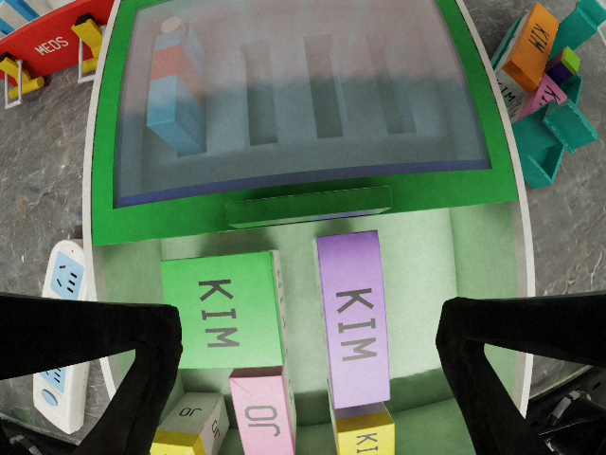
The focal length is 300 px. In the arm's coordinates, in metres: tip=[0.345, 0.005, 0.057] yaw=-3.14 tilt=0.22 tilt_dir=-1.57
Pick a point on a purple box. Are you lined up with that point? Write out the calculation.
Purple box: at (353, 322)
Going straight down, the gripper lands at: (306, 281)
Offset right in the picture ≈ 0.022 m
Offset up in the picture ≈ -0.013 m
Picture right, in the arm's axes = (cos(yaw), sin(yaw)) = (cos(-3.14), sin(-3.14)) = (-1.000, -0.002)
Picture up, in the arm's axes = (-sin(yaw), cos(yaw)) = (0.002, -1.000)
Move = offset right × picture right + offset up × picture up = 0.022 × (-1.000, -0.002) + (-0.013) × (0.002, -1.000) = (-0.022, 0.013) m
Target = tip + move = (0.345, 0.005) + (-0.022, 0.013) = (0.323, 0.018) m
Distance to move = √((-0.022)² + 0.013²) = 0.026 m
Lined up (within 0.02 m)? 0.026 ≥ 0.02, so no
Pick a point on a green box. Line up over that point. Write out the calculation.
Green box: at (246, 332)
Going straight down, the gripper lands at: (306, 281)
Offset right in the picture ≈ -0.031 m
Offset up in the picture ≈ -0.020 m
Picture right, in the arm's axes = (cos(yaw), sin(yaw)) = (cos(-3.14), sin(-3.14)) = (-1.000, -0.002)
Picture up, in the arm's axes = (-sin(yaw), cos(yaw)) = (0.002, -1.000)
Move = offset right × picture right + offset up × picture up = -0.031 × (-1.000, -0.002) + (-0.020) × (0.002, -1.000) = (0.031, 0.020) m
Target = tip + move = (0.345, 0.005) + (0.031, 0.020) = (0.376, 0.025) m
Distance to move = √(0.031² + 0.020²) = 0.037 m
Lined up before the move (within 0.02 m)? 0.037 ≥ 0.02, so no
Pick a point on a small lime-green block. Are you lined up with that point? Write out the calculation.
Small lime-green block: at (567, 63)
Going straight down, the gripper lands at: (306, 281)
Offset right in the picture ≈ 0.203 m
Offset up in the picture ≈ 0.160 m
Picture right, in the arm's axes = (cos(yaw), sin(yaw)) = (cos(-3.14), sin(-3.14)) = (-1.000, -0.002)
Picture up, in the arm's axes = (-sin(yaw), cos(yaw)) = (0.002, -1.000)
Move = offset right × picture right + offset up × picture up = 0.203 × (-1.000, -0.002) + 0.160 × (0.002, -1.000) = (-0.203, -0.160) m
Target = tip + move = (0.345, 0.005) + (-0.203, -0.160) = (0.142, -0.155) m
Distance to move = √((-0.203)² + (-0.160)²) = 0.258 m
Lined up (within 0.02 m)? 0.258 ≥ 0.02, so no
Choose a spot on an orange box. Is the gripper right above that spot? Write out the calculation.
Orange box: at (523, 80)
Going straight down, the gripper lands at: (306, 281)
Offset right in the picture ≈ 0.167 m
Offset up in the picture ≈ 0.148 m
Picture right, in the arm's axes = (cos(yaw), sin(yaw)) = (cos(-3.14), sin(-3.14)) = (-1.000, -0.002)
Picture up, in the arm's axes = (-sin(yaw), cos(yaw)) = (0.002, -1.000)
Move = offset right × picture right + offset up × picture up = 0.167 × (-1.000, -0.002) + 0.148 × (0.002, -1.000) = (-0.167, -0.148) m
Target = tip + move = (0.345, 0.005) + (-0.167, -0.148) = (0.178, -0.143) m
Distance to move = √((-0.167)² + (-0.148)²) = 0.223 m
Lined up (within 0.02 m)? 0.223 ≥ 0.02, so no
